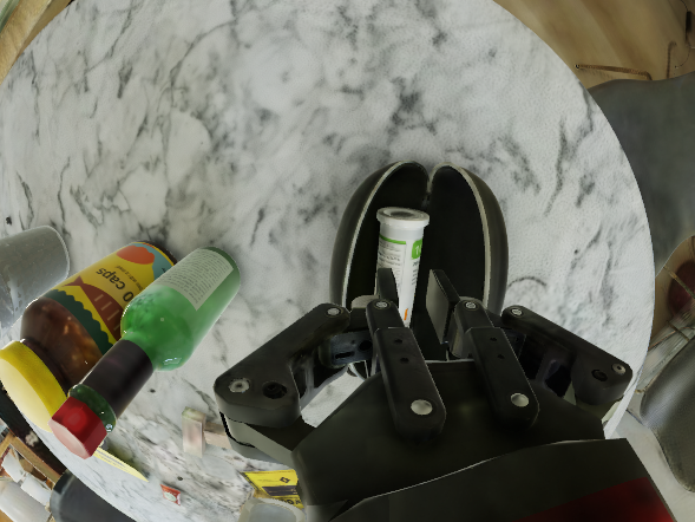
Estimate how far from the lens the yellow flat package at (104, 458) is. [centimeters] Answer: 38.0cm
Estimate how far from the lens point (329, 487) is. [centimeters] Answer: 5.7cm
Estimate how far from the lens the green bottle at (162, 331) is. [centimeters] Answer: 15.3cm
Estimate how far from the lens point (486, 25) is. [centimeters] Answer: 17.9cm
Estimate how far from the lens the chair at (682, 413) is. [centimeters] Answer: 70.9cm
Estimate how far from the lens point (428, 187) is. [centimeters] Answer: 21.7cm
